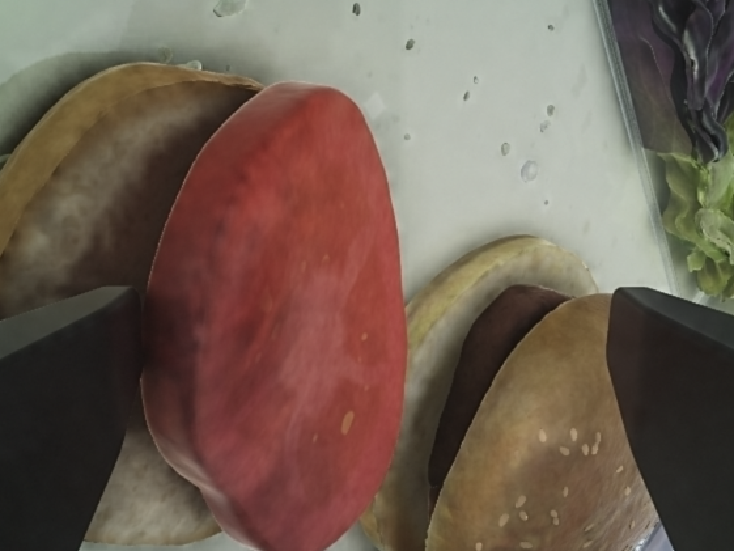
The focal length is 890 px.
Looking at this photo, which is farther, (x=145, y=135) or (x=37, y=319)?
(x=145, y=135)

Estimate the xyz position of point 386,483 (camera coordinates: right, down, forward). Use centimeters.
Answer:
(0.5, 4.8, 20.3)

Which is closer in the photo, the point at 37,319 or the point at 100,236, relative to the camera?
the point at 37,319

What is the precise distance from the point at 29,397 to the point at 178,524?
78 mm

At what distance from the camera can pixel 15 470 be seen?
0.08 m

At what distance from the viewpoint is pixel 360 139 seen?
0.14 meters

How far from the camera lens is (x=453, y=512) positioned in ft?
0.61

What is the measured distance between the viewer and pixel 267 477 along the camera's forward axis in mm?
140

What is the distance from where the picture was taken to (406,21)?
18.0cm

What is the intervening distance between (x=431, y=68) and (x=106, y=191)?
8.7 centimetres

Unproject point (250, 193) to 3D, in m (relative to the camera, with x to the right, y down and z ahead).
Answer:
(-0.015, -0.011, 0.113)

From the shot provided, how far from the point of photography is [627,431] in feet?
0.34

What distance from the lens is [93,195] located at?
12.4cm

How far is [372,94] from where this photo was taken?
179 millimetres

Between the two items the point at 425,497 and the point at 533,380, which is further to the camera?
the point at 425,497

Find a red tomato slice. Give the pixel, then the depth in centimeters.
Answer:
(241,403), 12.5 centimeters

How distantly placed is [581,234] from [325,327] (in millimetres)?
127

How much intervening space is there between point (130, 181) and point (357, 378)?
0.05 meters
